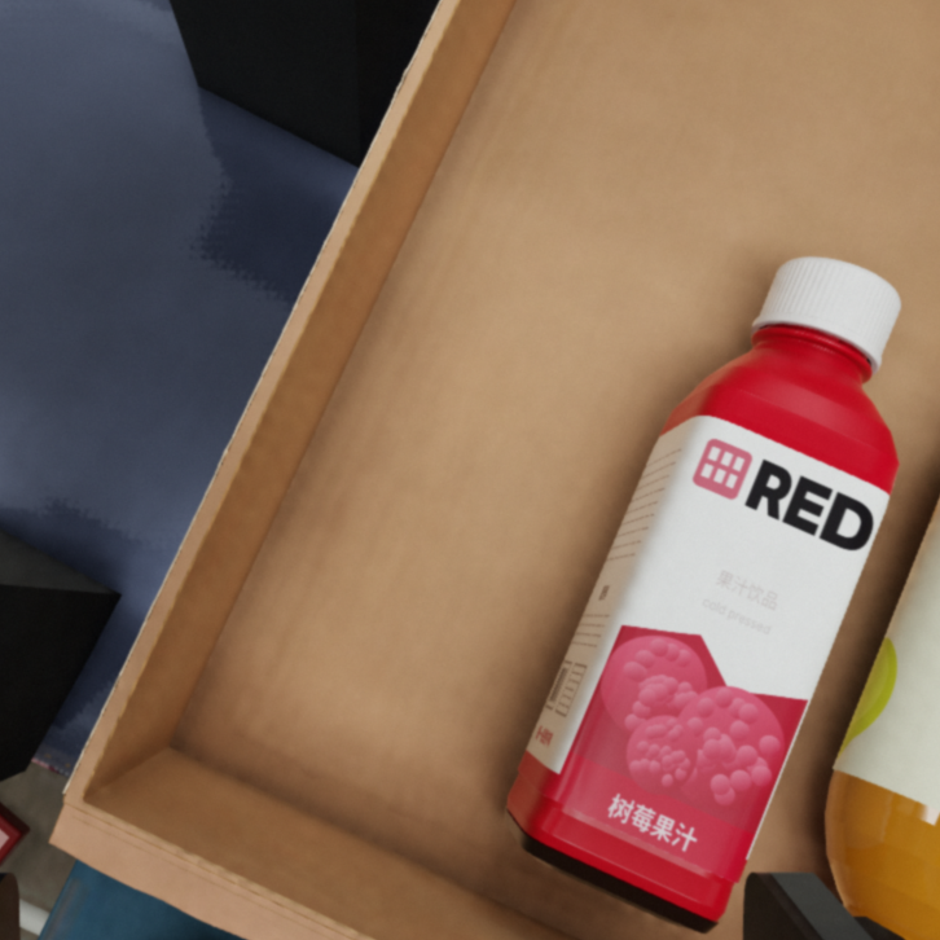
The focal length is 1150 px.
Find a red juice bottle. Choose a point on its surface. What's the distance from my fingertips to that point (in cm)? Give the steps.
Where the fingertips would meet: pixel (382, 925), depth ≈ 14.2 cm
Red juice bottle: pixel (689, 631), depth ≈ 30.9 cm
Ahead = object depth − fingertip depth = 30.9 − 14.2 = 16.7 cm
Right of the fingertips ≈ 8.3 cm
Down from the fingertips ≈ -1.3 cm
Straight-line distance = √(ahead² + right² + down²) = √(16.7² + 8.3² + (-1.3)²) = 18.7 cm
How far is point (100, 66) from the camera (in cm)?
87.4
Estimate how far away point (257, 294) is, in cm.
85.0
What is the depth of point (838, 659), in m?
0.368
